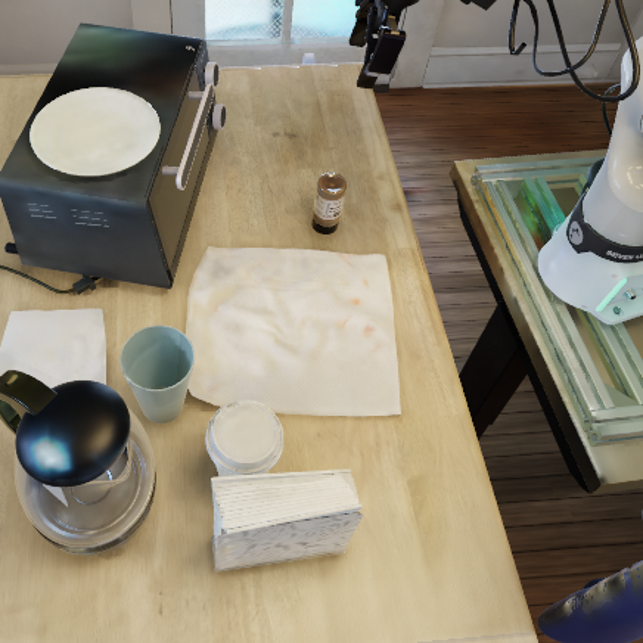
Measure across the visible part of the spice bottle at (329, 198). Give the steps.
Actual size ≈ 8.9 cm
Opposite edges: (325, 226), (334, 172)
Apparent size = √((334 − 325)² + (226 − 172)²) = 55 px
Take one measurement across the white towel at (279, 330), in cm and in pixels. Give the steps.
Actual size ≈ 30.2 cm
Opposite edges: (186, 329), (395, 333)
Apparent size = √((395 − 186)² + (333 − 329)²) = 209 px
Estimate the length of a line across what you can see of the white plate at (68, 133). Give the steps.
Actual size ≈ 17.2 cm
Opposite edges: (31, 141), (158, 122)
Apparent size = √((158 − 31)² + (141 − 122)²) = 128 px
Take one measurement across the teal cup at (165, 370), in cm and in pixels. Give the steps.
Actual size ≈ 8.4 cm
Opposite edges: (131, 387), (194, 356)
Apparent size = √((194 − 131)² + (387 − 356)²) = 70 px
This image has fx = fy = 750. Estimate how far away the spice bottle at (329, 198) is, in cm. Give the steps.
Distance = focal length × actual size / apparent size = 750 × 8.9 / 55 = 121.4 cm
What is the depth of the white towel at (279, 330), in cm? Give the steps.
Distance = focal length × actual size / apparent size = 750 × 30.2 / 209 = 108.4 cm
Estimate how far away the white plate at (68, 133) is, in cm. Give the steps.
Distance = focal length × actual size / apparent size = 750 × 17.2 / 128 = 100.8 cm
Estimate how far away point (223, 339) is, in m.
1.066
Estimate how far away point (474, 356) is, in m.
1.400
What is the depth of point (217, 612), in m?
0.845
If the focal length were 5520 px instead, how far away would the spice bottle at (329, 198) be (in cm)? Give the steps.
Distance = focal length × actual size / apparent size = 5520 × 8.9 / 55 = 893.2 cm
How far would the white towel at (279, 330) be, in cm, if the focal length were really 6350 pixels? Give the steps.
Distance = focal length × actual size / apparent size = 6350 × 30.2 / 209 = 917.6 cm
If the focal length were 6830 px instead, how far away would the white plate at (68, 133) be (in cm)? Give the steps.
Distance = focal length × actual size / apparent size = 6830 × 17.2 / 128 = 917.8 cm
